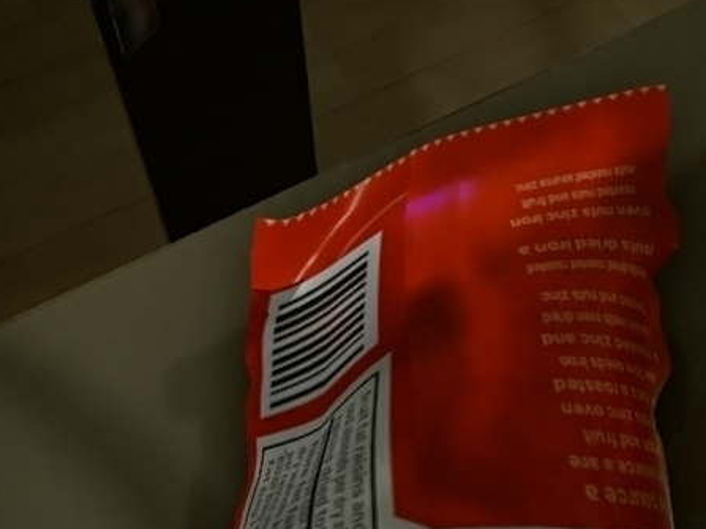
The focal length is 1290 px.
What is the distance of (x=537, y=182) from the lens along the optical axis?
0.538 feet

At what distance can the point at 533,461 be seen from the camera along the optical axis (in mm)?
134

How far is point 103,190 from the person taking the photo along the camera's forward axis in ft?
4.124

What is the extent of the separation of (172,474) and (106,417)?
1.2cm

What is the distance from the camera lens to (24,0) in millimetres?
1366

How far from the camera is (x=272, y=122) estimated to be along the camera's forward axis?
0.699 m

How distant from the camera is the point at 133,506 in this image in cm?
16.9

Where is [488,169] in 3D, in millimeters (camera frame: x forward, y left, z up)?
(168, -18, 12)

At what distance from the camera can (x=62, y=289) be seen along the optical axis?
1.210 meters

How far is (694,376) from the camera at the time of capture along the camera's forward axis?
17.4cm

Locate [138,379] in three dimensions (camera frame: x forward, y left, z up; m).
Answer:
(0.177, 0.029, -0.016)

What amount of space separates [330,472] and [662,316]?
2.43 inches

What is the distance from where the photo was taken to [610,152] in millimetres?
168

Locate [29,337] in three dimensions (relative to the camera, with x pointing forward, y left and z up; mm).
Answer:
(180, 45, -10)

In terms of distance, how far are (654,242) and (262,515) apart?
59 mm

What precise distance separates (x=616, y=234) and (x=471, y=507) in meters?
0.044
